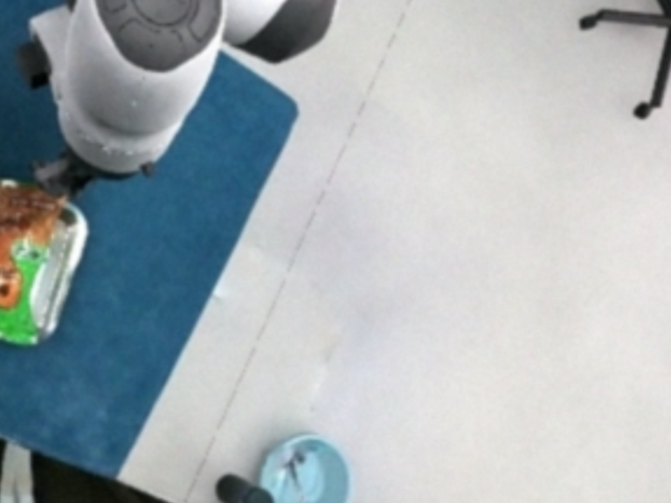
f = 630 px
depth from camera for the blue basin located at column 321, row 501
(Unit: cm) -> About 159.9cm
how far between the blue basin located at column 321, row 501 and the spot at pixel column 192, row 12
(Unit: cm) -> About 148.3cm
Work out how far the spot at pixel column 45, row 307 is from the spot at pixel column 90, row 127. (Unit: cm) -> About 39.4cm
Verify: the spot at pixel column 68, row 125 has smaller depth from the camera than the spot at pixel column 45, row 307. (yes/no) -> Yes
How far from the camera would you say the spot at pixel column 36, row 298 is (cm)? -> About 72.2cm
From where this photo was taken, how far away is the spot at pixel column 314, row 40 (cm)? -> About 45.2cm
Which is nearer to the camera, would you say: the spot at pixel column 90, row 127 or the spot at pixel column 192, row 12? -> The spot at pixel column 192, row 12
